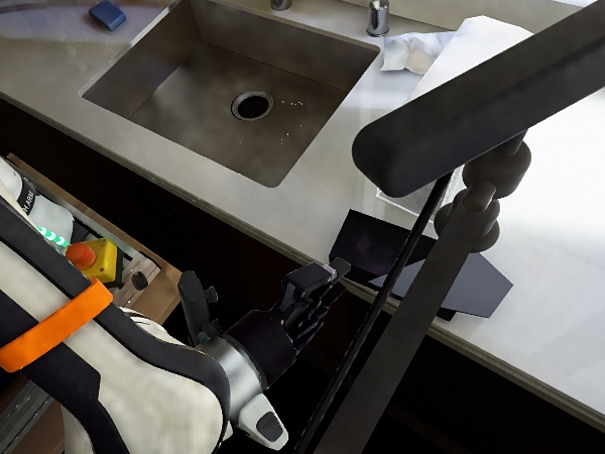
When pixel (356,255) and pixel (159,93) are compared by distance to the camera, the closer is pixel (356,255).
Going straight from pixel (486,187) to the blue sponge near (113,13) covers 43.9 inches.
Of pixel (223,200) and pixel (79,355), the one farther from the camera is pixel (223,200).
The blue sponge near (113,13) is at a depth of 42.0 inches.
The Euclidean distance from pixel (356,255) to pixel (163,58) measures 33.4 inches.
Along the camera's viewing axis, pixel (514,355) is 23.8 inches out.
